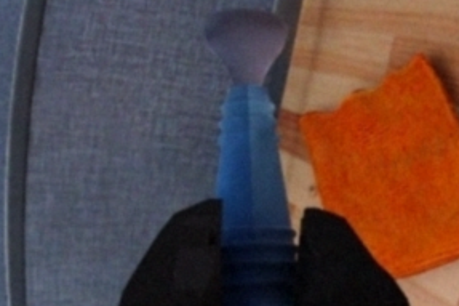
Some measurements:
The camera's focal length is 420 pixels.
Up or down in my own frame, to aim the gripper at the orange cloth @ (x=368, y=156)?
down
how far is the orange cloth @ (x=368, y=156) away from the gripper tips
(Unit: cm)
13.7cm
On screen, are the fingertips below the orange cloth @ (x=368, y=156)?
yes
